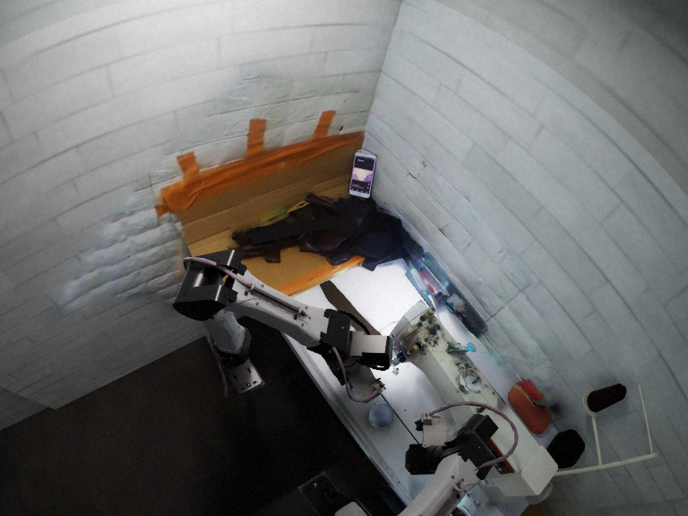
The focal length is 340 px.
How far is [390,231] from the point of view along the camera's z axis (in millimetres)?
1096

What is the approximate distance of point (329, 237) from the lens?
1083mm

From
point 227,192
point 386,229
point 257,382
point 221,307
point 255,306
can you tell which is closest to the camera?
point 221,307

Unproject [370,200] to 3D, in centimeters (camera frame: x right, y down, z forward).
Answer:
(9.7, -21.2, 123.5)

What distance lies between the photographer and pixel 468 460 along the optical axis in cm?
43.5

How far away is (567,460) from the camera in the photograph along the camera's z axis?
2.413 feet

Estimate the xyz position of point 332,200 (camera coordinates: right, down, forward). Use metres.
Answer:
(-0.041, -0.210, 1.224)

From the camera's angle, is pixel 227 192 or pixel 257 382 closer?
pixel 257 382

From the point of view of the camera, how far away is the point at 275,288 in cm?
97.1

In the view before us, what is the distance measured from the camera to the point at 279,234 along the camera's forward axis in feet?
3.450

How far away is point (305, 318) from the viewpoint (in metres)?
0.550

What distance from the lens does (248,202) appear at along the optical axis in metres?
1.027

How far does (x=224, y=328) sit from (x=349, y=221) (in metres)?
0.633

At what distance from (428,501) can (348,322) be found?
1.106ft

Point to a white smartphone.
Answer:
(365, 166)

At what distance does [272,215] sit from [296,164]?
0.192 meters

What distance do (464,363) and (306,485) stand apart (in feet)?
1.557

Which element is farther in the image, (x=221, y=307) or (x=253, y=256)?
(x=253, y=256)
